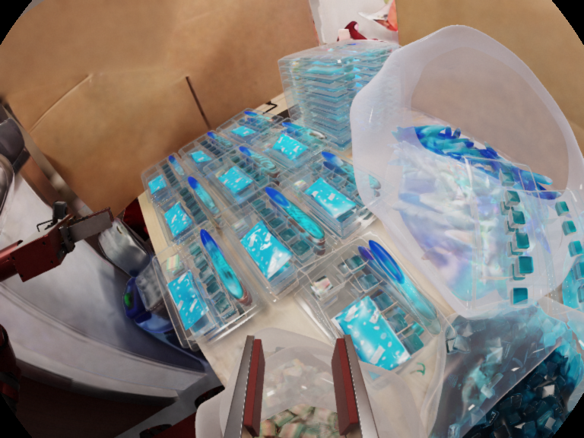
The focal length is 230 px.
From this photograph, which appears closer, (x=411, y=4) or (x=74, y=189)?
(x=411, y=4)

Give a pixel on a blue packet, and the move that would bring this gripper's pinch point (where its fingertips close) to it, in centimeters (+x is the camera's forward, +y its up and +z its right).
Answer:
(382, 348), offset (7.7, -5.2, 7.8)

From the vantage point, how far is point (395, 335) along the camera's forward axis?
181mm

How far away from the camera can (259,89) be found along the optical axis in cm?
65.4

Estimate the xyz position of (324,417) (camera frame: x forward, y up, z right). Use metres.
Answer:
(0.171, -0.195, 0.032)

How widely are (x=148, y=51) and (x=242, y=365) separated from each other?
0.612 meters

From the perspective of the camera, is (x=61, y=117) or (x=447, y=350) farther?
(x=61, y=117)

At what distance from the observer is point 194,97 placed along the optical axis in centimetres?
52.2

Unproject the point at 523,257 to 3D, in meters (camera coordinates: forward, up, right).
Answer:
(0.149, -0.038, 0.231)

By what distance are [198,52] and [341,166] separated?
47.2cm

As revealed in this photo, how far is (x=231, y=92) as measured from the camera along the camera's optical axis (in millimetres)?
593

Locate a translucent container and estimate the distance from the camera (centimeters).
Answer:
[503,237], 17.5 centimeters

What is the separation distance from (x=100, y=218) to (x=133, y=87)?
0.345 m

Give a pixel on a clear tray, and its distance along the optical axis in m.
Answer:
(169, 179), 0.444 m

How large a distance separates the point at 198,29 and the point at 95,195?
0.488 m

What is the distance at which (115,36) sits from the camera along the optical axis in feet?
0.938

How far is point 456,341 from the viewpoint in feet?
0.540

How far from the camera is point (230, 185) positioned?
37.8 centimetres

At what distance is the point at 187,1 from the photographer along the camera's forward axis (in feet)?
1.111

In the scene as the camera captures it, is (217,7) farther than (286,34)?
No
